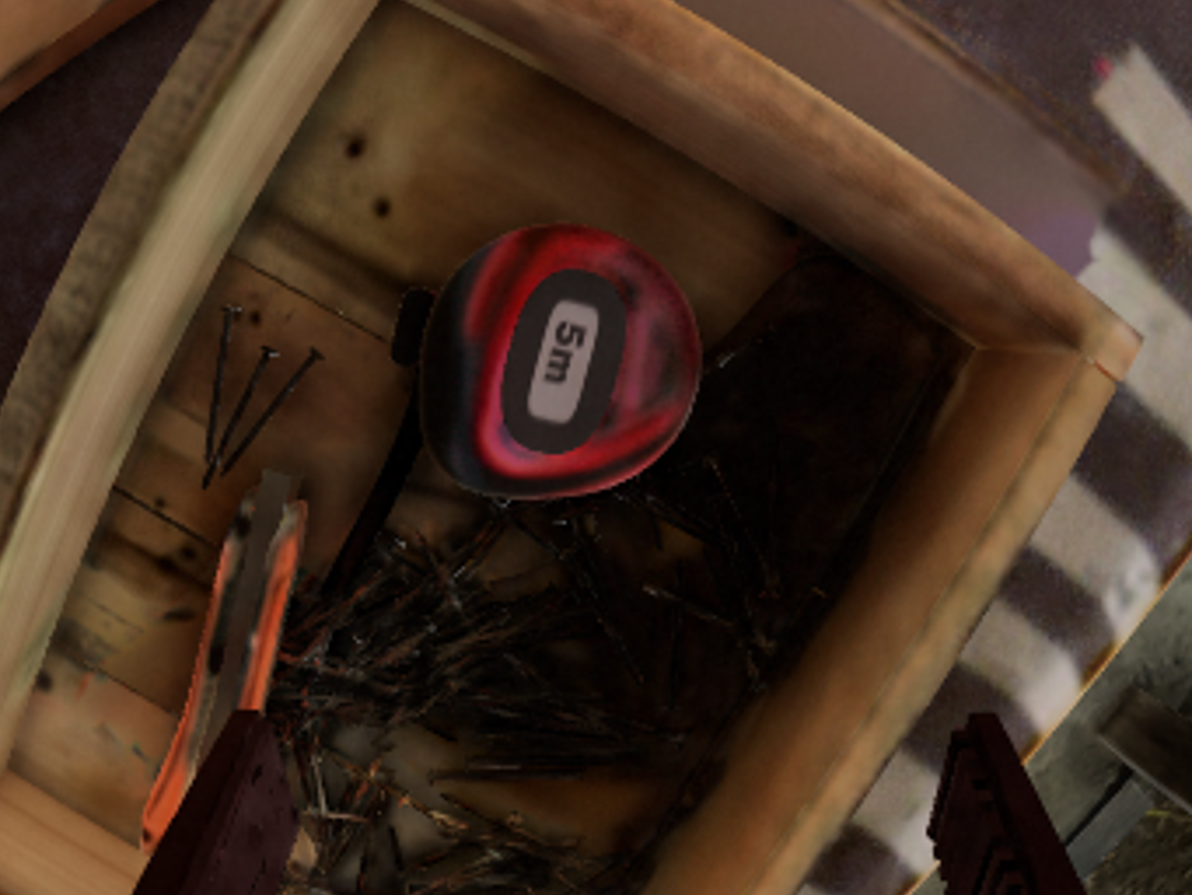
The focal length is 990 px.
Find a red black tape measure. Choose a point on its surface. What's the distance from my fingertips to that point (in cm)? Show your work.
Where the fingertips would meet: pixel (611, 781), depth ~ 13.4 cm
Red black tape measure: pixel (550, 396), depth ~ 24.5 cm
Ahead = object depth - fingertip depth = 24.5 - 13.4 = 11.1 cm
Right of the fingertips ~ -1.9 cm
Down from the fingertips ~ -7.2 cm
Straight-line distance = sqrt(ahead**2 + right**2 + down**2) = sqrt(11.1**2 + (-1.9)**2 + (-7.2)**2) = 13.4 cm
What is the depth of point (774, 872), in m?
0.257
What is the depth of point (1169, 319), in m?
0.337
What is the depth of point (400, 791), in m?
0.310
